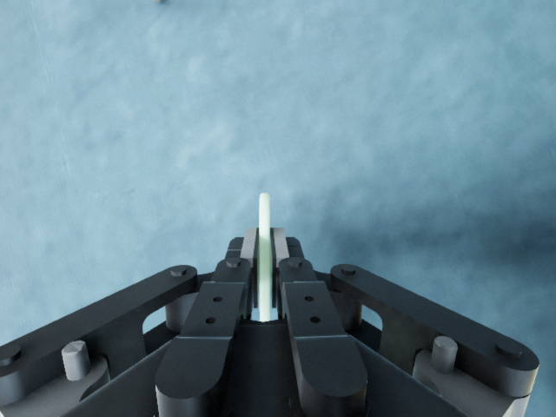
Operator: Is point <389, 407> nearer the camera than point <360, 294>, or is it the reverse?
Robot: Point <389, 407> is the nearer one.
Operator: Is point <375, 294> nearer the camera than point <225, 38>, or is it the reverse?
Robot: Point <375, 294> is the nearer one.
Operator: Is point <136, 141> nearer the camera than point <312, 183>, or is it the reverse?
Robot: Point <312, 183> is the nearer one.
